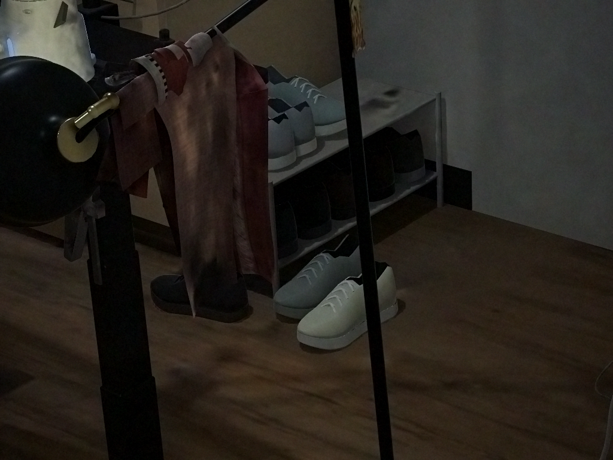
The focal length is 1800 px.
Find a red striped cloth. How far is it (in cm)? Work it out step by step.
Pixel: (199, 173)
Opposite edges: (177, 41), (187, 292)
Size in the image = √((187 - 177)² + (292 - 41)²) = 251 px
Real size ≈ 31.5 cm
Depth = focal length · real size / size in the image = 1800 · 31.5 / 251 = 225.9 cm
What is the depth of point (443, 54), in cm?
420.0
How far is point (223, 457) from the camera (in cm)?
341.3
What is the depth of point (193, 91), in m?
2.13
